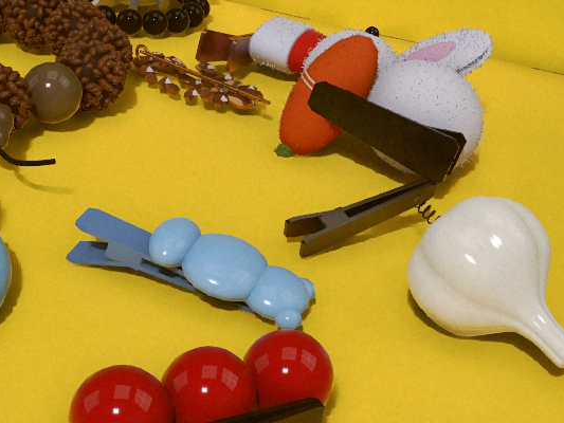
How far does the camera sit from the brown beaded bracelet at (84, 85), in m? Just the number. 0.305
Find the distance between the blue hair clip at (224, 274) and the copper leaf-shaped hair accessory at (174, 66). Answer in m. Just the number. 0.125
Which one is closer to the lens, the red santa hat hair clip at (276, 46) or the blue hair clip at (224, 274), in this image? blue hair clip
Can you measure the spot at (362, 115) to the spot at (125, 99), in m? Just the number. 0.078
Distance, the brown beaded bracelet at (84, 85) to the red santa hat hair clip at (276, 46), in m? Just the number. 0.072
